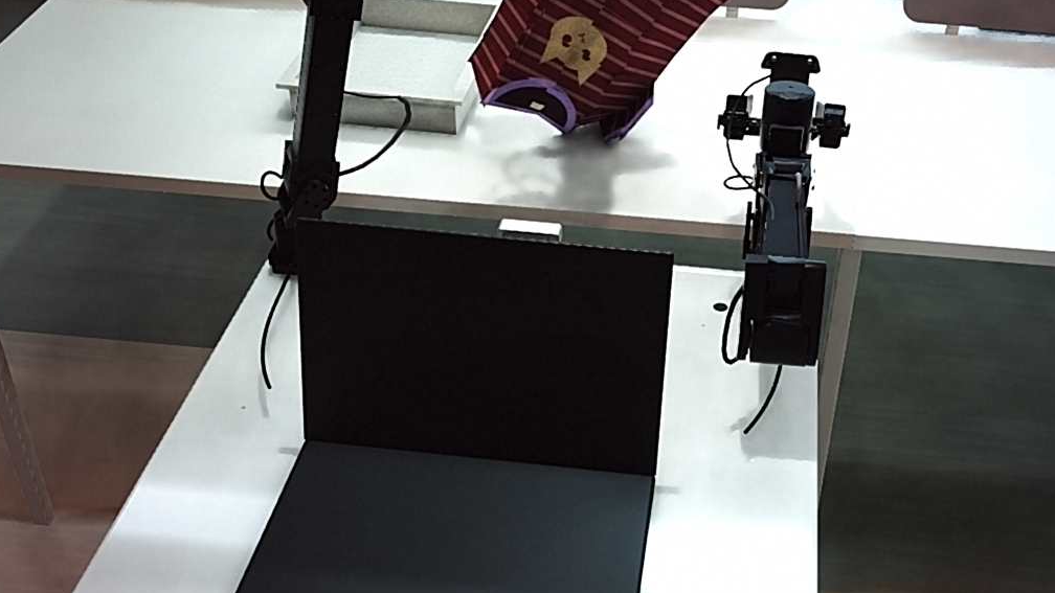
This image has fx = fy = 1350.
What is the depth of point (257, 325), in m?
1.640
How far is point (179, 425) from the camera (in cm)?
149.2
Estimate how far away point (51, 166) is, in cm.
192.3
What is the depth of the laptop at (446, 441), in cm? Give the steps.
True size: about 37.9 cm
Endpoints: (303, 425), (657, 466)
Size in the image = sqrt((657 - 303)^2 + (466 - 425)^2) = 356 px
Distance = focal length * true size / size in the image = 1350 * 37.9 / 356 = 143.7 cm
